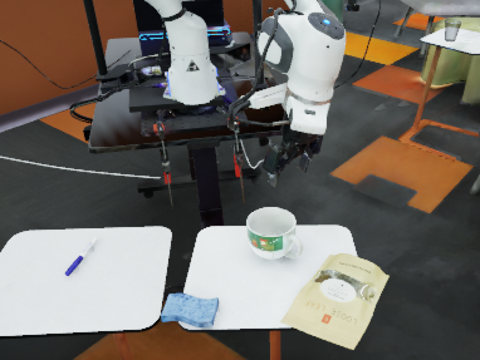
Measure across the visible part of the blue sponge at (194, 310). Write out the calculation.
Actual size ≈ 11.0 cm
Opposite edges: (164, 307), (215, 313)
Size in pixels = √((215 − 164)² + (313 − 307)²) = 51 px
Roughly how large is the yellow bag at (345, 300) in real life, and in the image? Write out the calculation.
Actual size ≈ 16.5 cm
Opposite edges: (305, 283), (373, 312)
Size in pixels = √((373 − 305)² + (312 − 283)²) = 74 px
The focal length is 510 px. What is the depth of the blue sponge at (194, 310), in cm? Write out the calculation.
Distance from the camera = focal length × actual size ÷ size in pixels = 510 × 11.0 ÷ 51 = 110.0 cm
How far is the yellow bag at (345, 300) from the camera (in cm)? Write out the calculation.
Distance from the camera = focal length × actual size ÷ size in pixels = 510 × 16.5 ÷ 74 = 113.7 cm
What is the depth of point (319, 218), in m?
2.455
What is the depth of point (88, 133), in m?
1.496
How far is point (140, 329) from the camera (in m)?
1.044
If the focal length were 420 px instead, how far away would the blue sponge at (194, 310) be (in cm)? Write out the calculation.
Distance from the camera = focal length × actual size ÷ size in pixels = 420 × 11.0 ÷ 51 = 90.6 cm
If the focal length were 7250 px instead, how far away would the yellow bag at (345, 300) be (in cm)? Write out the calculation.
Distance from the camera = focal length × actual size ÷ size in pixels = 7250 × 16.5 ÷ 74 = 1616.6 cm
